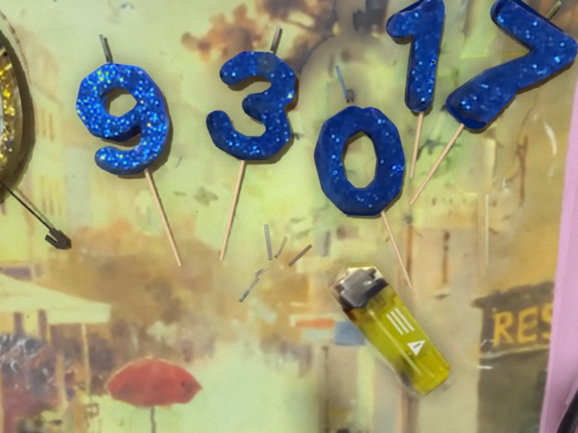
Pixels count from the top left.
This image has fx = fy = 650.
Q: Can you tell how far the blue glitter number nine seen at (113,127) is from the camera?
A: 317 millimeters
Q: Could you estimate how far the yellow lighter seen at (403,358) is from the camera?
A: 344 millimeters
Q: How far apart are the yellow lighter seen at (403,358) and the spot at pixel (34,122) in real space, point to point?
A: 226 millimeters
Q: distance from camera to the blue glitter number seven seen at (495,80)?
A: 312 millimeters
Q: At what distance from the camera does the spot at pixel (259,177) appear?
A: 332 millimeters
